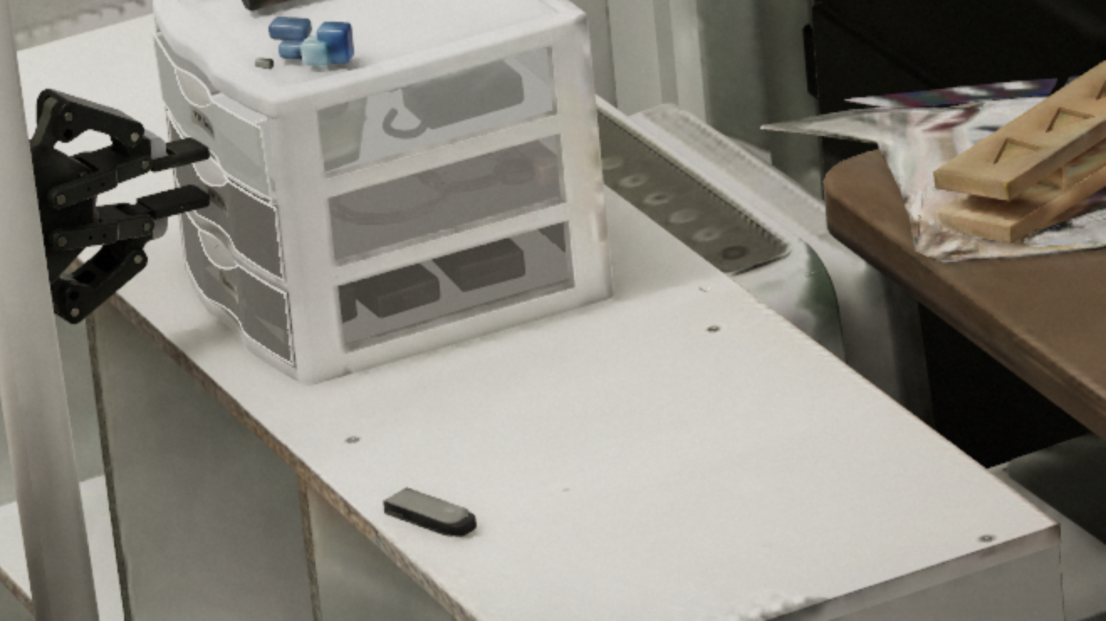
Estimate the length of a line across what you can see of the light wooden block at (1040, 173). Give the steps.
Actual size ≈ 6.7 cm
Endpoints: (1007, 122), (1064, 211)
Apparent size = √((1064 - 1007)² + (211 - 122)²) = 106 px
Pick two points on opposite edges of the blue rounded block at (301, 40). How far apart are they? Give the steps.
Actual size ≈ 4.9 cm
Endpoints: (270, 37), (353, 46)
Apparent size = √((353 - 270)² + (46 - 37)²) = 83 px
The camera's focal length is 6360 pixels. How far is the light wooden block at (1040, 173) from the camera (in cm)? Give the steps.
Distance from the camera = focal length × actual size / apparent size = 6360 × 6.7 / 106 = 402.0 cm
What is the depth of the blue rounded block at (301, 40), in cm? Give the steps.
Distance from the camera = focal length × actual size / apparent size = 6360 × 4.9 / 83 = 375.5 cm
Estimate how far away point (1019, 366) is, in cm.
368.1
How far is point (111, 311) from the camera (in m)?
3.734
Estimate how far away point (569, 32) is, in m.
3.541
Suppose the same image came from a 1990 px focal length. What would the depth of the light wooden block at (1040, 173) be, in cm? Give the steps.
Distance from the camera = focal length × actual size / apparent size = 1990 × 6.7 / 106 = 125.8 cm
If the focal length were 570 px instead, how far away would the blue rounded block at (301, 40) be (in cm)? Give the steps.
Distance from the camera = focal length × actual size / apparent size = 570 × 4.9 / 83 = 33.7 cm
